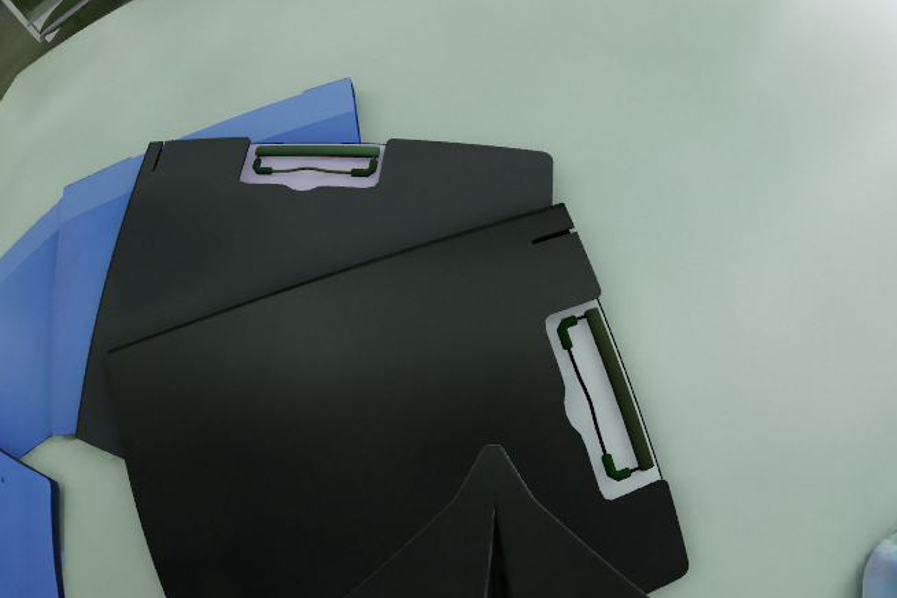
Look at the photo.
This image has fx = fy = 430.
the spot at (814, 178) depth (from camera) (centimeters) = 28.4
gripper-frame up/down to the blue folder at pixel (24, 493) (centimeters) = down by 14.3
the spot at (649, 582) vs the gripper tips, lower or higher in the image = lower
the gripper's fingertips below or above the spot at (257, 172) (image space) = below
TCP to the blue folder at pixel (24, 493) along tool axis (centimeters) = 2.5
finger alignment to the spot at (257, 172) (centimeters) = left by 16.3, up by 6.7
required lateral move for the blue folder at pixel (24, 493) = left
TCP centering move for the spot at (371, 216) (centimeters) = left by 7.3, up by 3.6
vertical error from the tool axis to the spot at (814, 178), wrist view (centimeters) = up by 7.5
